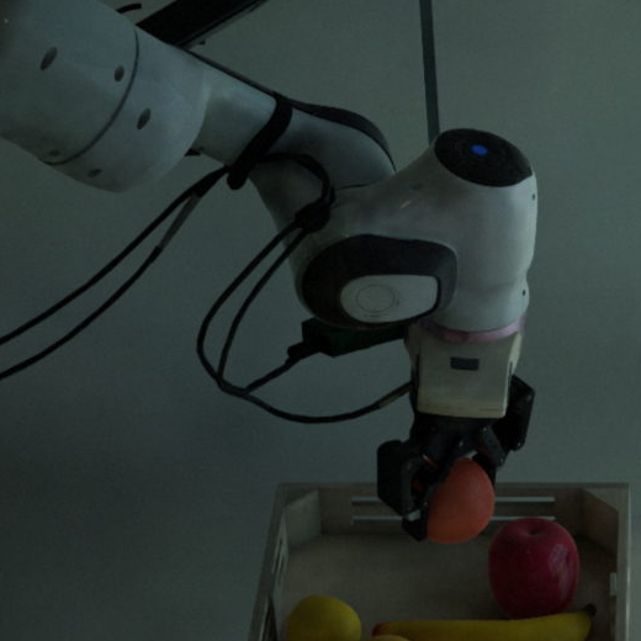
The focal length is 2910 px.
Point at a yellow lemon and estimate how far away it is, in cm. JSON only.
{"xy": [333, 628], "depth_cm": 234.7}
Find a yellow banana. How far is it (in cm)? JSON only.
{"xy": [439, 637], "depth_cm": 234.1}
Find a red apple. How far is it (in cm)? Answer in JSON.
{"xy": [539, 586], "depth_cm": 236.6}
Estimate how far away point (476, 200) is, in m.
2.03
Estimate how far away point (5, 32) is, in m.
1.86
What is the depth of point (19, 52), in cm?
186.7
